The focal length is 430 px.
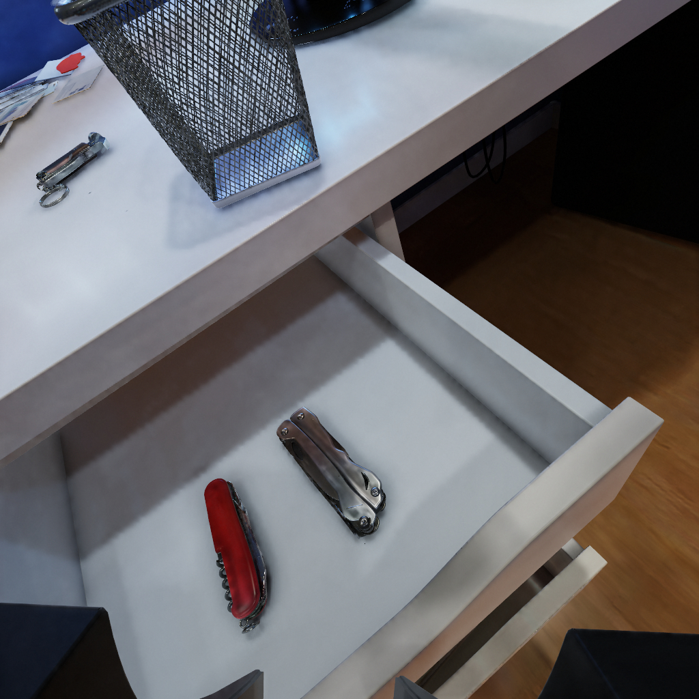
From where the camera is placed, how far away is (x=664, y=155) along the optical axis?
3.026ft

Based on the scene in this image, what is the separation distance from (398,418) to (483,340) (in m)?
0.10

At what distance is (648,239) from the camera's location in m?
1.06

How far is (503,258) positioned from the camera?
1.16 metres

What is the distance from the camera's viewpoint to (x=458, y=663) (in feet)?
1.35

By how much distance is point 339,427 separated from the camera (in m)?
0.31

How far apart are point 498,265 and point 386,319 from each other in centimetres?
89.7

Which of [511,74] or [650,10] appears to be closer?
[511,74]

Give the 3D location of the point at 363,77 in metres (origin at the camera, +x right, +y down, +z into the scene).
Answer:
(0.010, -0.203, 0.319)

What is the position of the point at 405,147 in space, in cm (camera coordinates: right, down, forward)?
(3.3, -12.1, 25.6)

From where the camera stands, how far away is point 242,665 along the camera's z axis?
241 mm

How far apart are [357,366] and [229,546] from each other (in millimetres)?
155

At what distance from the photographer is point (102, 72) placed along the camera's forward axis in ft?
1.85

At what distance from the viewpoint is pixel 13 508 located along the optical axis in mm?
287

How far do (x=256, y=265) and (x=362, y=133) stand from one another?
11.0 centimetres

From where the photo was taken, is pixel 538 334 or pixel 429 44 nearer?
pixel 429 44

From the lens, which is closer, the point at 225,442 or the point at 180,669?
the point at 180,669
